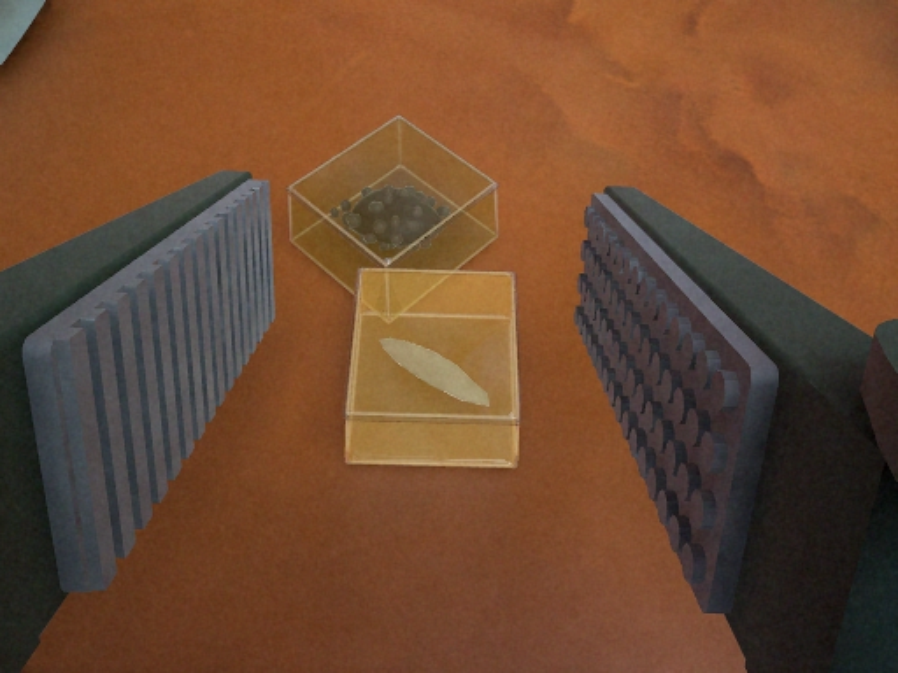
For my lab report, what is the width of the transparent block at x=432, y=372? -> Around 2.8 cm
